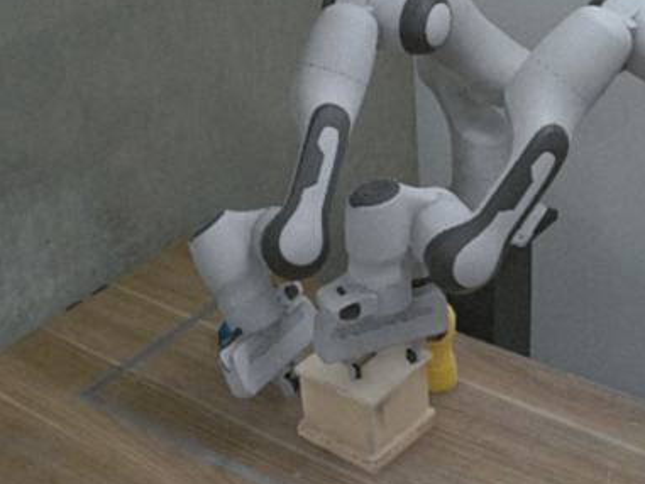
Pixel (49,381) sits 6.6 ft from the camera.
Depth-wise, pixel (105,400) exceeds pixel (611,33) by 1.3 ft.
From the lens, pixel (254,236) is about 5.9 ft away.
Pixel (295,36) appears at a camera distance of 8.4 ft.
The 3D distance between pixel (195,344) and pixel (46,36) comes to 1.9 ft.
